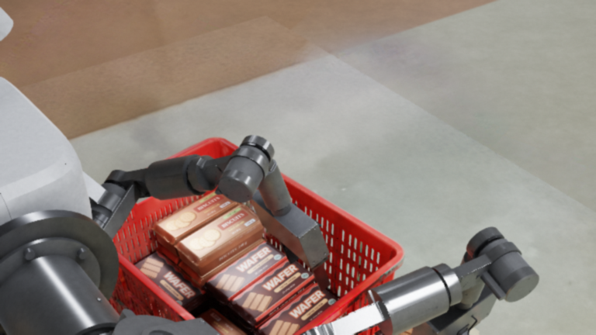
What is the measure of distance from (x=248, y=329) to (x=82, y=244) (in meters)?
0.900

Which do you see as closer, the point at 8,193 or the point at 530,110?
the point at 8,193

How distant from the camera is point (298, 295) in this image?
1.628 m

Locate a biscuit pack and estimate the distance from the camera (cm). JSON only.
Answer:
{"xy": [217, 238], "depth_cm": 164.3}

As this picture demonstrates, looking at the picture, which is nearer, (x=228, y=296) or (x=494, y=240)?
(x=494, y=240)

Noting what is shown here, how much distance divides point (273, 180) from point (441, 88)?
2.109 m

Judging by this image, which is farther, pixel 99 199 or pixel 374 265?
pixel 374 265

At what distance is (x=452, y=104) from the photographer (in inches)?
119.47

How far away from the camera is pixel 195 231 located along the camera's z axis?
1.660m

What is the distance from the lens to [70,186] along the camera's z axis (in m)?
0.738

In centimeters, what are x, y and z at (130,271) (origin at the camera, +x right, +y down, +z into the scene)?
(-32.4, 20.1, 136.3)

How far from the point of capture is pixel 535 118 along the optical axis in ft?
9.612

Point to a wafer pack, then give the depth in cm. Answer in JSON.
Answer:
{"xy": [274, 291], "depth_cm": 160.3}

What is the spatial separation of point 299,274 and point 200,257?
235mm

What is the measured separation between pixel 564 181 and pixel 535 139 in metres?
0.286

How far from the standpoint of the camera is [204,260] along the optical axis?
159.9cm

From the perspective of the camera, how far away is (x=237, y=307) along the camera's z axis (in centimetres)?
156.9

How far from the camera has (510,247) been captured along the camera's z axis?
1027mm

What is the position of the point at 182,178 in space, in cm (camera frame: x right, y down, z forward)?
(-19.4, 1.9, 118.3)
